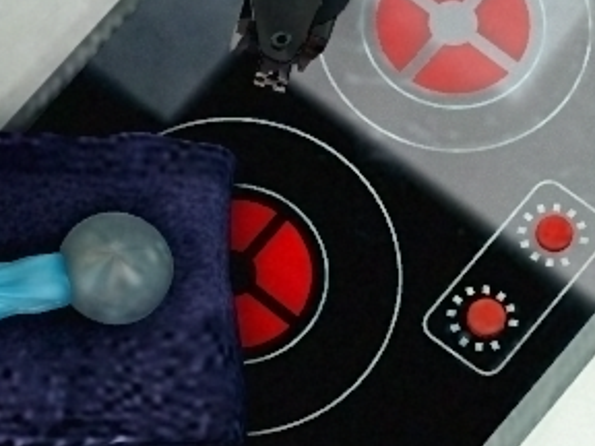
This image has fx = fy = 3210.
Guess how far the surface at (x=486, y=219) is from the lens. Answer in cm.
104.4 centimetres.
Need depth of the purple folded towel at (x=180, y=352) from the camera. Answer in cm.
The purple folded towel at (x=180, y=352) sits about 101.0 centimetres away.
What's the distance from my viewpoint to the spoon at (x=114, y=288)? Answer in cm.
The depth is 100.6 centimetres.
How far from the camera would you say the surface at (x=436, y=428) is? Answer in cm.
102.0 centimetres from the camera.
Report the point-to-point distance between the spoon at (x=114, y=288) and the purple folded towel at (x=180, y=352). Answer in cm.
Best guess: 2.9 centimetres.
